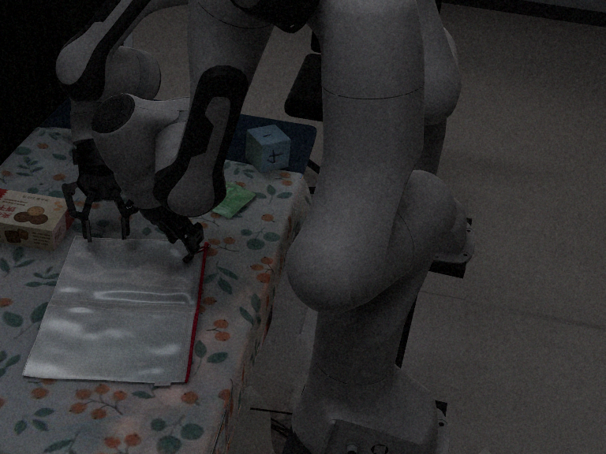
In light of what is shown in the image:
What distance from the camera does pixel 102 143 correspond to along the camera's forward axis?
113.9 cm

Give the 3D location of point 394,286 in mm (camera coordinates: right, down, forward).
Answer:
(111, 73, 1004)

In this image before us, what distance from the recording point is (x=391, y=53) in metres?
0.817

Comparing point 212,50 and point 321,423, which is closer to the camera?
point 212,50

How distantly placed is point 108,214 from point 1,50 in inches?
25.54

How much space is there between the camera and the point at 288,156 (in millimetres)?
1722

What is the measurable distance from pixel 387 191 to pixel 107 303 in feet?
2.108

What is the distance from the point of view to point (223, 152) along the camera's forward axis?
1.070 meters

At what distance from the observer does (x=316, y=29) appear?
849 millimetres

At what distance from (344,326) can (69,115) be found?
1.073m

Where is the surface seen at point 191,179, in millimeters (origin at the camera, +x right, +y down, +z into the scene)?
(-148, -63, 1089)

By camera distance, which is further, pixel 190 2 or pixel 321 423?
pixel 321 423

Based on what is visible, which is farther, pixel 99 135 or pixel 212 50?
pixel 99 135

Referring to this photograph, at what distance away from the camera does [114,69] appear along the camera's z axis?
129.6 centimetres

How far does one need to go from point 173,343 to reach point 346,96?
59.3cm

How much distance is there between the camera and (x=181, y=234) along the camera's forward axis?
4.426 ft

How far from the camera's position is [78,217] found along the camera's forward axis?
4.611 feet
